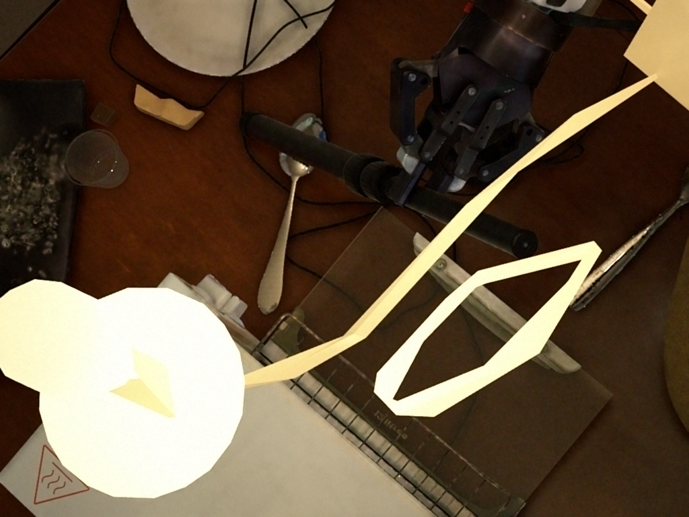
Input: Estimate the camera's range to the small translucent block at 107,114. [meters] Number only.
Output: 1.62
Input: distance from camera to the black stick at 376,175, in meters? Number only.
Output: 1.27
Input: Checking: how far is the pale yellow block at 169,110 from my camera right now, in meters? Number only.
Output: 1.60
